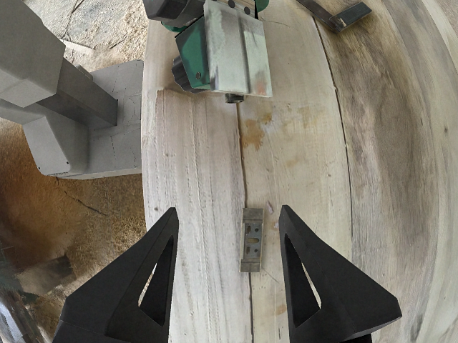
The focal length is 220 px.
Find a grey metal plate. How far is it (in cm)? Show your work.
Position in the image: (249, 251)
Edges: (240, 239), (262, 240)
Apparent size = sqrt((262 - 240)^2 + (240 - 239)^2) = 22 px
Real size ≈ 2.7 cm
Depth = focal length * real size / apparent size = 220 * 2.7 / 22 = 27.0 cm
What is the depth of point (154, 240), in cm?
8.3
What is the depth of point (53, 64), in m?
0.386
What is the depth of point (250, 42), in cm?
18.2
